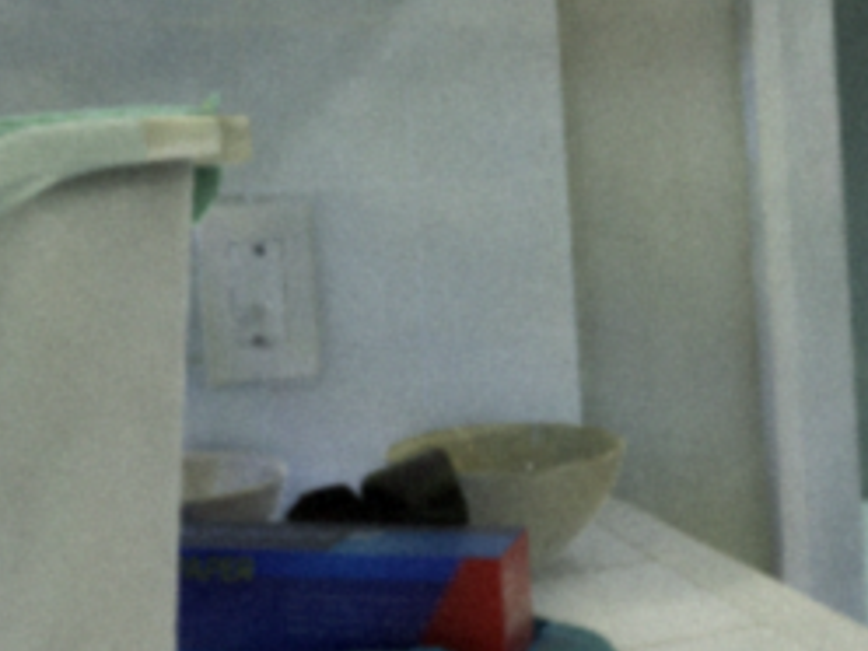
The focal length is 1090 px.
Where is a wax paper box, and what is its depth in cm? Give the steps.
Pixel: (365, 593)
Edge pixels: (354, 650), (357, 525)
Apparent size = √((357 − 354)² + (650 − 525)²) = 125 px
Real size ≈ 5.7 cm
Depth = focal length × real size / apparent size = 1090 × 5.7 / 125 = 49.7 cm
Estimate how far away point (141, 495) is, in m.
0.284
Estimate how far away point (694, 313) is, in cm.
81.3
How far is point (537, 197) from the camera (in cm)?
77.5
